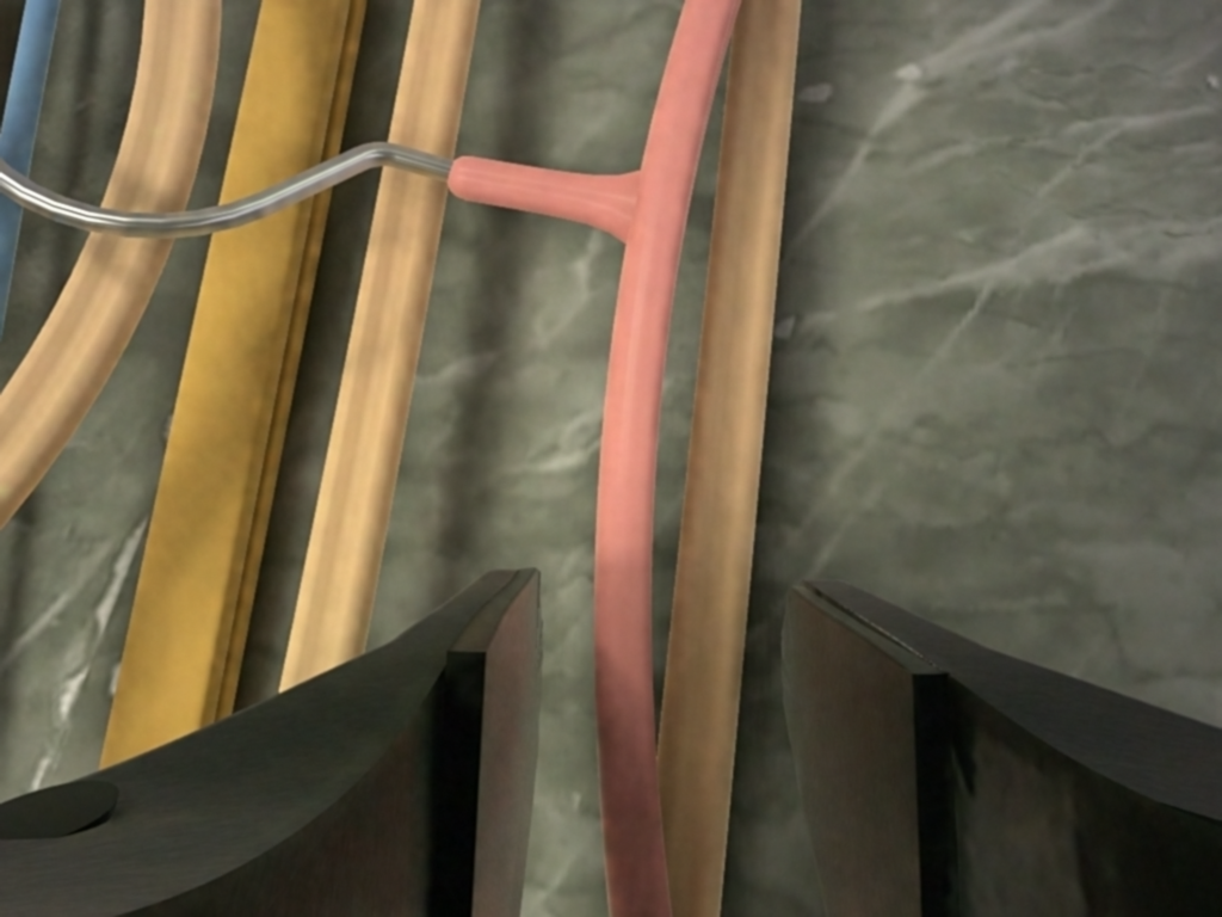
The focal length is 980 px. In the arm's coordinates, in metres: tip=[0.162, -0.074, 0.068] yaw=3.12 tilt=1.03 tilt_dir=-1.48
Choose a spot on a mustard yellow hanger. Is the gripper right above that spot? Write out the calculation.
Mustard yellow hanger: pixel (193, 545)
Spot straight below the gripper: (688, 583)
Gap right in the picture ≈ -0.066 m
Gap up in the picture ≈ 0.006 m
Picture right, in the arm's axes = (cos(yaw), sin(yaw)) = (cos(3.12), sin(3.12)) = (-1.000, 0.022)
Picture up, in the arm's axes = (-sin(yaw), cos(yaw)) = (-0.022, -1.000)
Move = gap right × picture right + gap up × picture up = -0.066 × (-1.000, 0.022) + 0.006 × (-0.022, -1.000) = (0.066, -0.007) m
Goal = tip + move = (0.162, -0.074) + (0.066, -0.007) = (0.228, -0.081) m
Distance to move = √(0.066² + (-0.007)²) = 0.066 m
Lined up (within 0.02 m)? 0.066 ≥ 0.02, so no
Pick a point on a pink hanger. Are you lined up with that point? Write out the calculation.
Pink hanger: pixel (689, 93)
Spot straight below the gripper: (688, 583)
Gap right in the picture ≈ 0.004 m
Gap up in the picture ≈ 0.053 m
Picture right, in the arm's axes = (cos(yaw), sin(yaw)) = (cos(3.12), sin(3.12)) = (-1.000, 0.022)
Picture up, in the arm's axes = (-sin(yaw), cos(yaw)) = (-0.022, -1.000)
Move = gap right × picture right + gap up × picture up = 0.004 × (-1.000, 0.022) + 0.053 × (-0.022, -1.000) = (-0.005, -0.053) m
Goal = tip + move = (0.162, -0.074) + (-0.005, -0.053) = (0.157, -0.127) m
Distance to move = √((-0.005)² + (-0.053)²) = 0.053 m
Lined up (within 0.02 m)? 0.053 ≥ 0.02, so no
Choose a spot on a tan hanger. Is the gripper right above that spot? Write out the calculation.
Tan hanger: pixel (713, 491)
Spot straight below the gripper: (688, 583)
Gap right in the picture ≈ 0.005 m
Gap up in the picture ≈ 0.009 m
Picture right, in the arm's axes = (cos(yaw), sin(yaw)) = (cos(3.12), sin(3.12)) = (-1.000, 0.022)
Picture up, in the arm's axes = (-sin(yaw), cos(yaw)) = (-0.022, -1.000)
Move = gap right × picture right + gap up × picture up = 0.005 × (-1.000, 0.022) + 0.009 × (-0.022, -1.000) = (-0.005, -0.009) m
Goal = tip + move = (0.162, -0.074) + (-0.005, -0.009) = (0.157, -0.083) m
Distance to move = √((-0.005)² + (-0.009)²) = 0.010 m
Lined up (within 0.02 m)? 0.010 < 0.02, so yes
